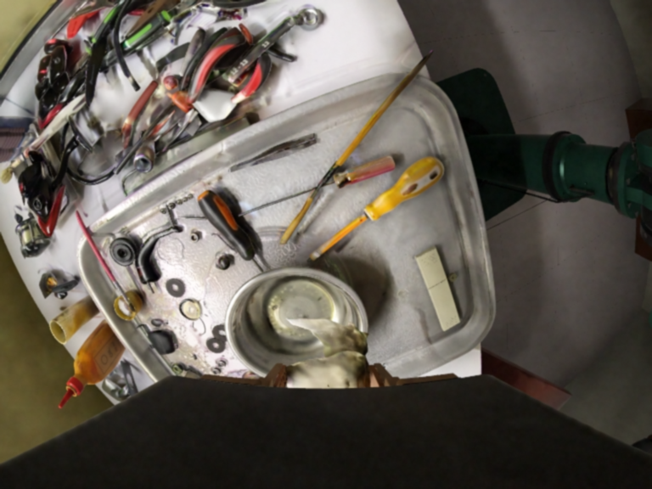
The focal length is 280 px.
How far does the hand need to go straight ahead to be even with the small baitcasting reel near [37, 244]?
5.3 cm

Report the horizontal and vertical correction that brings the gripper in line with the small baitcasting reel near [37, 244].
36.2 cm left; 8.5 cm up

Must the end effector translate rightward to align with the yellow screwdriver near [419, 177]?
yes

